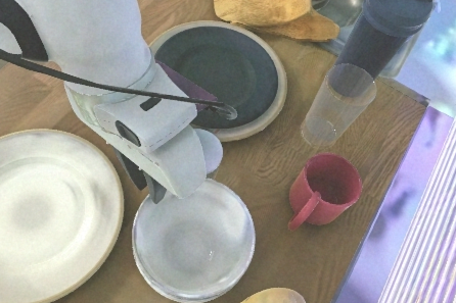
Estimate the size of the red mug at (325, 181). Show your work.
True span ~ 10.5 cm
Edge pixels: (325, 153), (325, 224)
Span in the image = 224 - 153 = 71 px
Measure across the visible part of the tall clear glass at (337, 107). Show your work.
True span ~ 6.7 cm
Edge pixels: (318, 90), (352, 121)
Span in the image = sqrt((352 - 318)**2 + (121 - 90)**2) = 46 px
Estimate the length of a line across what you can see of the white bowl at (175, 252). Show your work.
True span ~ 15.2 cm
Edge pixels: (136, 258), (253, 224)
Span in the image = sqrt((253 - 136)**2 + (258 - 224)**2) = 122 px
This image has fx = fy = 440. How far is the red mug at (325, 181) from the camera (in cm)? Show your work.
Depth = focal length * true span / span in the image = 440 * 10.5 / 71 = 65.1 cm
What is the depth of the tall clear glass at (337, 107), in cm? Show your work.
Depth = focal length * true span / span in the image = 440 * 6.7 / 46 = 64.1 cm
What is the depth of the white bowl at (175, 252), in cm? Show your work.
Depth = focal length * true span / span in the image = 440 * 15.2 / 122 = 54.8 cm
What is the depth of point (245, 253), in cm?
55.1
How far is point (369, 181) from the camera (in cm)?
70.9
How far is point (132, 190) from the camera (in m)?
0.67
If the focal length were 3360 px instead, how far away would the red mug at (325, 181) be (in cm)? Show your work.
Depth = focal length * true span / span in the image = 3360 * 10.5 / 71 = 496.9 cm
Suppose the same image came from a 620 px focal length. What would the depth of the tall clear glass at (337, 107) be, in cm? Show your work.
Depth = focal length * true span / span in the image = 620 * 6.7 / 46 = 90.3 cm
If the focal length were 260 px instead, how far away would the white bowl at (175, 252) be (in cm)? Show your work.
Depth = focal length * true span / span in the image = 260 * 15.2 / 122 = 32.4 cm
